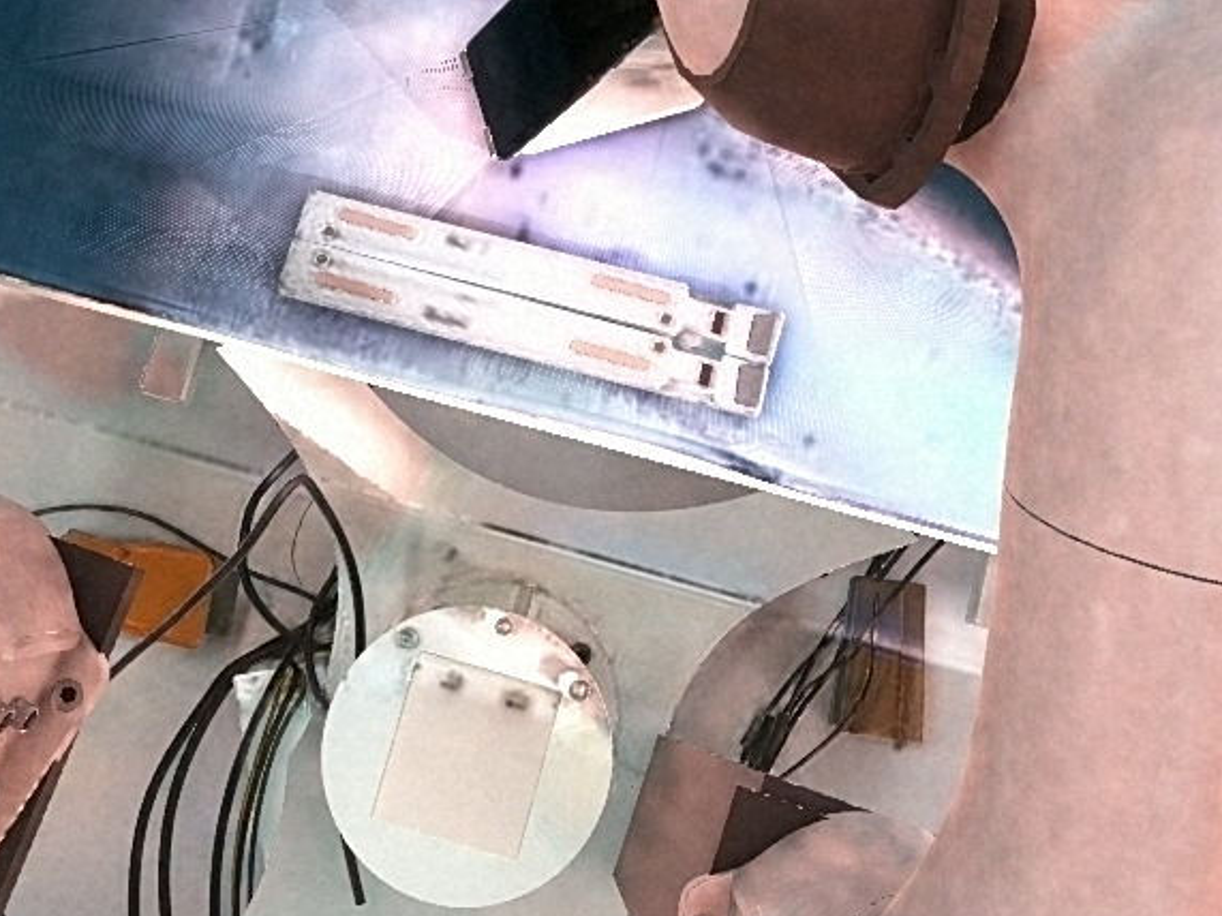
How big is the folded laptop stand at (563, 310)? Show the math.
Actual span ≈ 27.1 cm
Opposite edges: (291, 239), (770, 364)
Span in pixels = √((770 - 291)² + (364 - 239)²) = 495 px
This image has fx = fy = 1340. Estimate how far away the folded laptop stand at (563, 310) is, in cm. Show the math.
Depth = focal length × actual span / span in pixels = 1340 × 27.1 / 495 = 73.4 cm
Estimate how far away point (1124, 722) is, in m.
0.262
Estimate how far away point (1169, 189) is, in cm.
24.4
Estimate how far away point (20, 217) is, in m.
0.759
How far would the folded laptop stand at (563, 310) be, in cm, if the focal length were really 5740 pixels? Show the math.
Depth = focal length × actual span / span in pixels = 5740 × 27.1 / 495 = 314.3 cm
